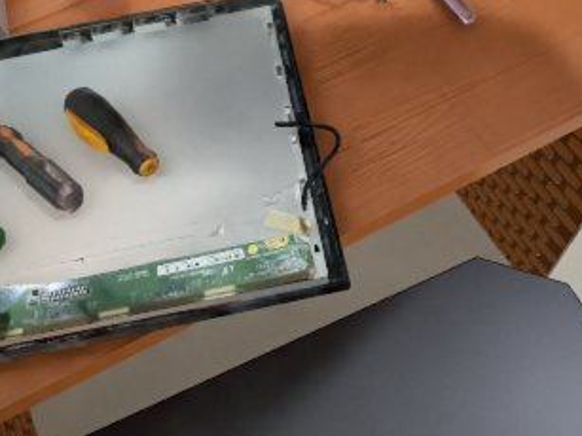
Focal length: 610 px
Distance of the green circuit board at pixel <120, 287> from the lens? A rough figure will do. 35 centimetres
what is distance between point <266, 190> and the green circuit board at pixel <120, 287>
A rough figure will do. 10 centimetres
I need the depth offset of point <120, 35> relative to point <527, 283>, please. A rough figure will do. -13 centimetres
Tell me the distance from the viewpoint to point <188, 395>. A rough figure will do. 56 centimetres
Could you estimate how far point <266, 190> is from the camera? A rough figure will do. 37 centimetres
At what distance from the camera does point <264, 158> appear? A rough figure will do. 38 centimetres
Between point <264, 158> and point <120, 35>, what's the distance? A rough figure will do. 15 centimetres
